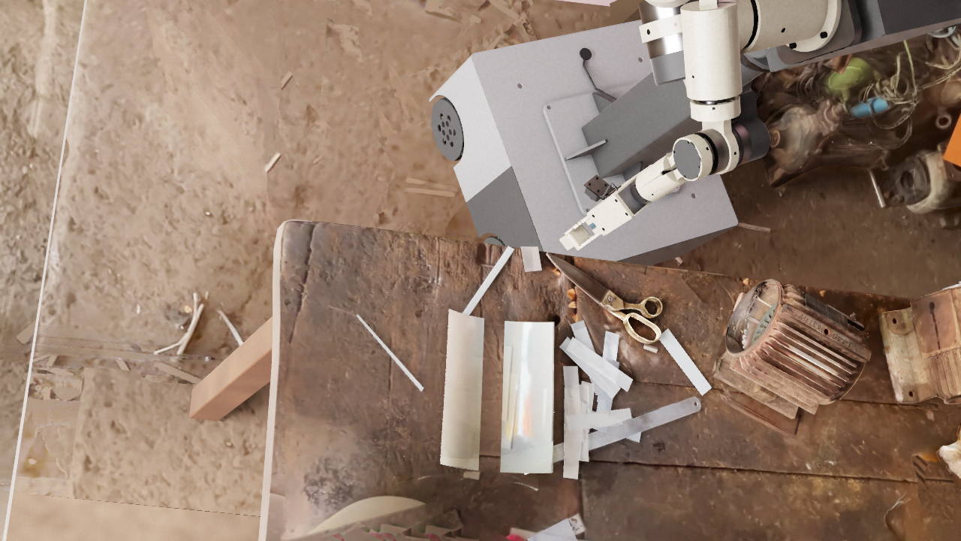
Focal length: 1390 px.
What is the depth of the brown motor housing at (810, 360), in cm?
217.4
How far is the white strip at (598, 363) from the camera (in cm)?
222.8
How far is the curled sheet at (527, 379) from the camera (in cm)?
209.9
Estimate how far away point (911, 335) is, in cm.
236.7
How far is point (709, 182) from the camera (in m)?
3.063
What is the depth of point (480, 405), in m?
2.046
